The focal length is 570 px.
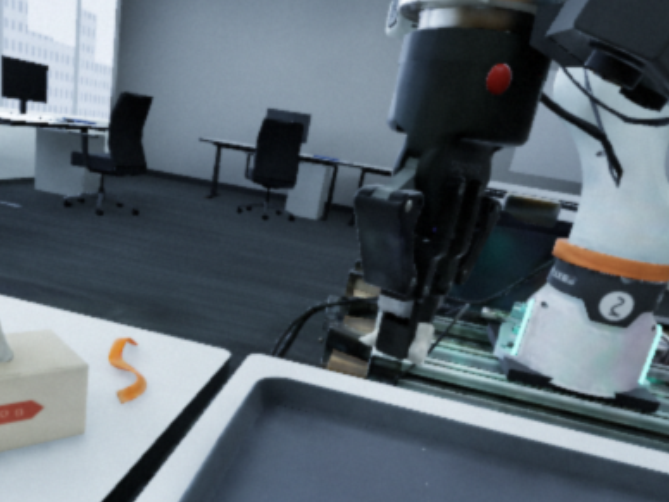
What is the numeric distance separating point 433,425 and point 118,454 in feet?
0.876

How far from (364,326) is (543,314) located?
0.286m

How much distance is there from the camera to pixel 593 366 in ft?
2.324

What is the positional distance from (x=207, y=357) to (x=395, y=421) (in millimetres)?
222

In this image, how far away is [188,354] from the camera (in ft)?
1.960

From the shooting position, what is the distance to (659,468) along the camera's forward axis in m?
0.548

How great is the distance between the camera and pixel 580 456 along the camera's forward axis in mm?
483

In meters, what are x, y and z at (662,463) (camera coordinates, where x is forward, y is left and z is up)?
(0.561, -0.304, -0.206)

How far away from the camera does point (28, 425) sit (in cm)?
36.4

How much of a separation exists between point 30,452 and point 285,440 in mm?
194

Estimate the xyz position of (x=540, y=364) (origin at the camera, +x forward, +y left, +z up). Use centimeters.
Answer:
(73.2, -24.8, -14.8)

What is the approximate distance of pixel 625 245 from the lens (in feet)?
2.266

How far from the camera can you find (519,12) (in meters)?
0.304

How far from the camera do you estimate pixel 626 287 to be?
2.271ft

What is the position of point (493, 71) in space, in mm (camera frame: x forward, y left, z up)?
(299, -71, 79)

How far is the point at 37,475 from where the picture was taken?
0.341 metres
